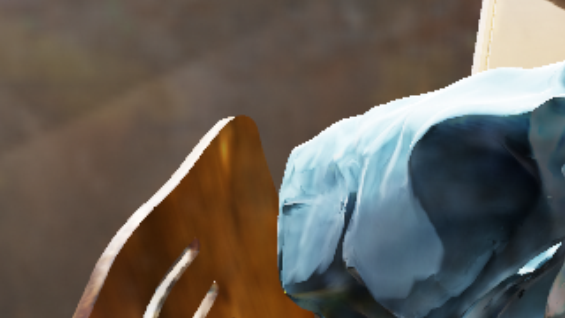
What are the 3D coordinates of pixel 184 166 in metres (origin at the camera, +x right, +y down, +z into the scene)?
(-0.067, 0.006, 0.776)

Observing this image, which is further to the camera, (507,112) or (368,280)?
(368,280)

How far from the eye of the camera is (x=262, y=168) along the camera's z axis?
2.782 feet

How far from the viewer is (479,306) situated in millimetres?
579

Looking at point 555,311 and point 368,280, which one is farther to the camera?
point 368,280

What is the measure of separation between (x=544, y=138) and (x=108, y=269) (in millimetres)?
271

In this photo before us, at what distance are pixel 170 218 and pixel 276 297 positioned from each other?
164 millimetres

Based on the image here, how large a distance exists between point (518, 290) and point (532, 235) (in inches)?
1.27

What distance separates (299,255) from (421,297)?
0.10 metres

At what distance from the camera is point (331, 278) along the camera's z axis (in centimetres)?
62.5

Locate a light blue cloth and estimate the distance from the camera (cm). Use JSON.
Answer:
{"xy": [532, 191], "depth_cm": 57.9}

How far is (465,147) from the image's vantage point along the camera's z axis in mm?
575

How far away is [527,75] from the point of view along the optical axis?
611 millimetres

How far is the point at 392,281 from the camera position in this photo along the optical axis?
0.58 meters

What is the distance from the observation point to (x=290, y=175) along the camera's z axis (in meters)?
0.67

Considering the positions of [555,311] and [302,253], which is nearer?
[555,311]

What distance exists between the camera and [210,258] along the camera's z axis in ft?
2.58

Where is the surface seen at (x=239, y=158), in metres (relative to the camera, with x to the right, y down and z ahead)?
(-0.032, -0.001, 0.830)
